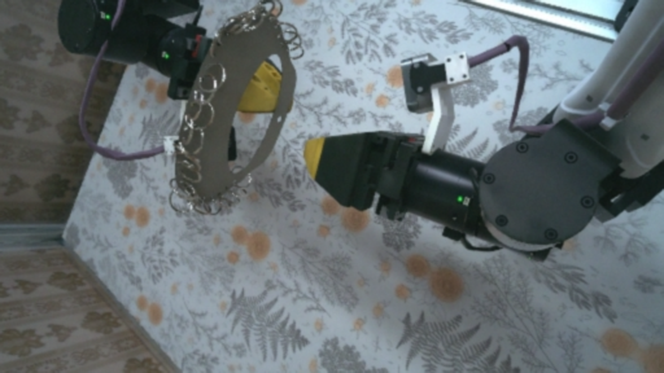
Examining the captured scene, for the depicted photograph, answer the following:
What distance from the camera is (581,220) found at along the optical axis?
7.88 inches

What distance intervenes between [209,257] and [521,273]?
1.561ft

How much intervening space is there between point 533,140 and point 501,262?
0.940ft

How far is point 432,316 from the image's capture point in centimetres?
49.7

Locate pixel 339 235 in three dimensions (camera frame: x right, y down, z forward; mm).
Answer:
(10, 68, 566)

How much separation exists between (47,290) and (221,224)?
408 mm

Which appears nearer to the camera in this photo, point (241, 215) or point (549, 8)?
point (549, 8)

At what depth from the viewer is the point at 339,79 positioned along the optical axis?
0.584 metres

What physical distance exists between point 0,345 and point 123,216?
0.271 meters

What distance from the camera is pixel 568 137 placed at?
0.210 meters

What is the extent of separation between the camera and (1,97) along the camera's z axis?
2.423 ft

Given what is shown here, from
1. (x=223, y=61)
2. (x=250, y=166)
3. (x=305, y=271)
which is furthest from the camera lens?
(x=305, y=271)

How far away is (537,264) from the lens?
17.59 inches

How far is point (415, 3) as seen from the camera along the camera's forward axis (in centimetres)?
53.7

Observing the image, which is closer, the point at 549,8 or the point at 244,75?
the point at 244,75

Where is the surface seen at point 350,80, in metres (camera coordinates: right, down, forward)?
(0.027, -0.150, 0.575)

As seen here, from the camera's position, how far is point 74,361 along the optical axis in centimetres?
66.3
